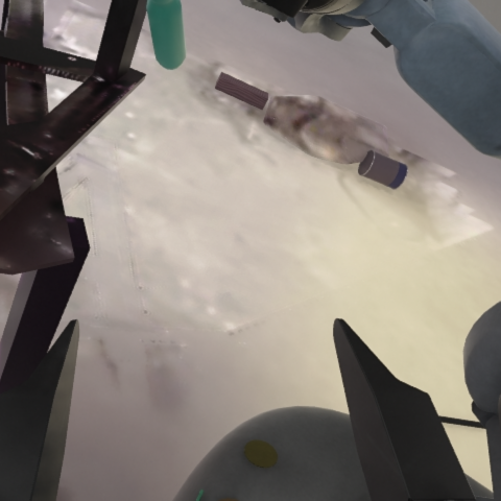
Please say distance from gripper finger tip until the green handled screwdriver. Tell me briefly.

About 26.8 centimetres.

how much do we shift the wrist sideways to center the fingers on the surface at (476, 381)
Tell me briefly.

For the surface at (476, 381): 23.3 centimetres to the right.

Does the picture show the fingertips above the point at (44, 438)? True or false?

True.

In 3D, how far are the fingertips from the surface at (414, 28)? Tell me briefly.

44.9 centimetres.

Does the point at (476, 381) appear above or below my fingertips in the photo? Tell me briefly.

In the photo, the point at (476, 381) is below the fingertips.

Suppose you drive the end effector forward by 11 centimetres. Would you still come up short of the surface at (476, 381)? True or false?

True

